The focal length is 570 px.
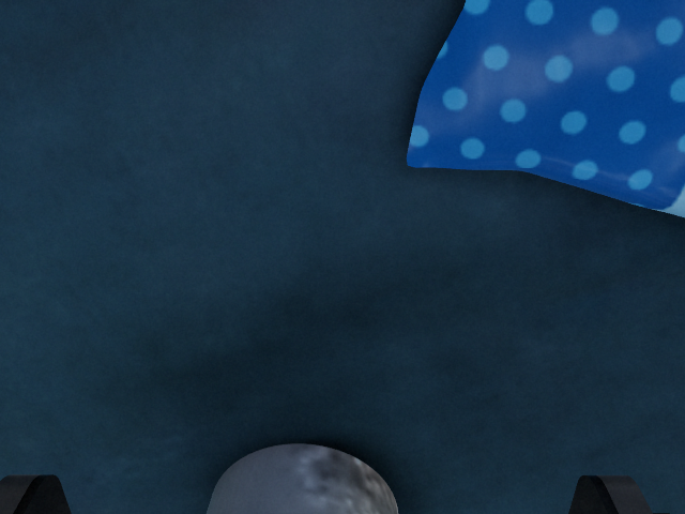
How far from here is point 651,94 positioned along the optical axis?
0.104 metres

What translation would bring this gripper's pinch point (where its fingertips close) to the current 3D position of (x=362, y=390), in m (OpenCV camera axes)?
(0.009, -0.004, 0.053)

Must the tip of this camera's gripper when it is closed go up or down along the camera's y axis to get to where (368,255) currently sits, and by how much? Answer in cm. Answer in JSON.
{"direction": "up", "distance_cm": 4.0}

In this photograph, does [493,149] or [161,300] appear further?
[161,300]

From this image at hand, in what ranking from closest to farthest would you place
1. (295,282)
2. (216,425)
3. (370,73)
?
1. (370,73)
2. (295,282)
3. (216,425)

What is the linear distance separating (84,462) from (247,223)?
0.094 meters

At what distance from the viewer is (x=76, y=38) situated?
4.74 inches

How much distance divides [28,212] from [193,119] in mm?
48

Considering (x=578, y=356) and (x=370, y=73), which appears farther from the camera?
(x=578, y=356)

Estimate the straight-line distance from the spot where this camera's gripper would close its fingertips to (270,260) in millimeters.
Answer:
56

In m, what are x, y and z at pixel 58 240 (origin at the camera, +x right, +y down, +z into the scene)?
(-0.070, -0.004, 0.140)

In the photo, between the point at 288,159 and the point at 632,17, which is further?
the point at 288,159

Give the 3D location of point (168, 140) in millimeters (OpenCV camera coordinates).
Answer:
(-39, -26, 129)

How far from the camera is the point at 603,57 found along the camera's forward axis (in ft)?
0.339

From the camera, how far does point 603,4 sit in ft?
0.332

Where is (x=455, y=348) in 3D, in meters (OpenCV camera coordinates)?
(0.029, 0.024, 0.148)

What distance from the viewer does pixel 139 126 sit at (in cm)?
12.8

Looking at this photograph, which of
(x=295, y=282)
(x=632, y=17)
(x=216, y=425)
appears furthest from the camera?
(x=216, y=425)

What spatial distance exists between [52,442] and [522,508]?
0.460ft

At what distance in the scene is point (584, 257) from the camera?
13.6cm

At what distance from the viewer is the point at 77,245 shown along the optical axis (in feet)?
0.461

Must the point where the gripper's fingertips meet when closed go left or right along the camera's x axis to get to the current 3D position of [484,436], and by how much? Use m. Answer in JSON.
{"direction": "right", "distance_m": 0.043}

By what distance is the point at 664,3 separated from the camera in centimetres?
10.0

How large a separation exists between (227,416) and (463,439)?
6.7 cm

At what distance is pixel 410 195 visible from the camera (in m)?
0.132
